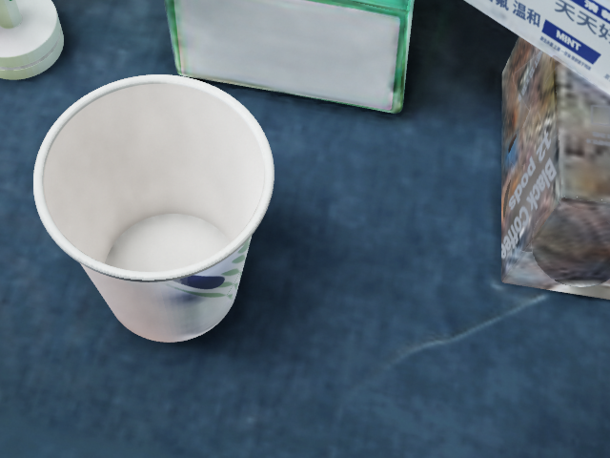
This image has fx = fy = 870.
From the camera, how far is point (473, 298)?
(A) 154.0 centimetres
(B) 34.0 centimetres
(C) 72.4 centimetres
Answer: B
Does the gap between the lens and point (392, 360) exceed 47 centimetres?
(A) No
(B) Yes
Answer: A
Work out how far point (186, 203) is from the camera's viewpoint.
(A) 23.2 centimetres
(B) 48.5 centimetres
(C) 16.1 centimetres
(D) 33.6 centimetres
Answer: D
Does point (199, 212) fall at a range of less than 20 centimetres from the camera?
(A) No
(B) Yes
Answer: A
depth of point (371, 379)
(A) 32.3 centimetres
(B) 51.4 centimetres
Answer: A
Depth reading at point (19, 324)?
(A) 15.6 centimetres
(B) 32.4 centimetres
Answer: B
